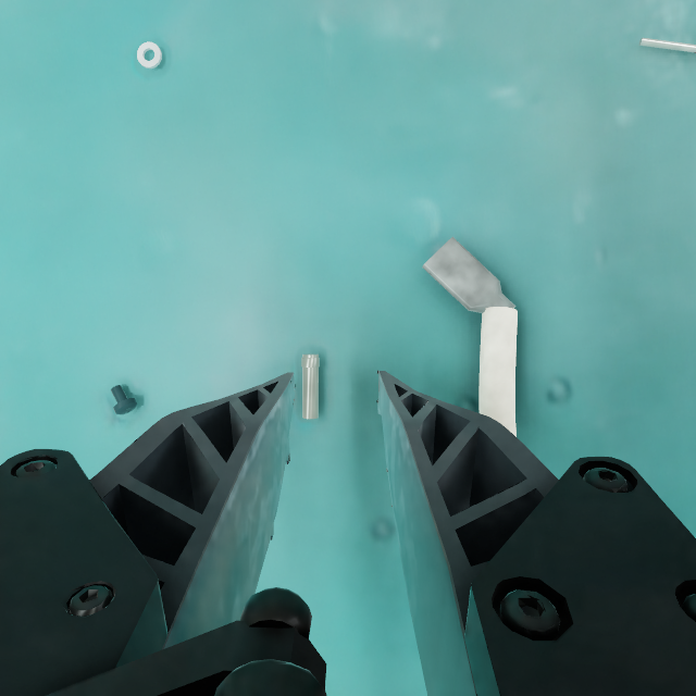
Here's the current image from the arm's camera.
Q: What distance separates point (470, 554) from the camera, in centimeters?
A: 6.2
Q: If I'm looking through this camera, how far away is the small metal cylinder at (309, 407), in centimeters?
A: 14.7
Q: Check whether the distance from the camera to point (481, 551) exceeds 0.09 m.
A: No
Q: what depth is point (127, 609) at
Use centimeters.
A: 4.0
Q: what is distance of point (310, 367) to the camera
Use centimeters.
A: 14.6
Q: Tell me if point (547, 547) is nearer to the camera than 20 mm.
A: No
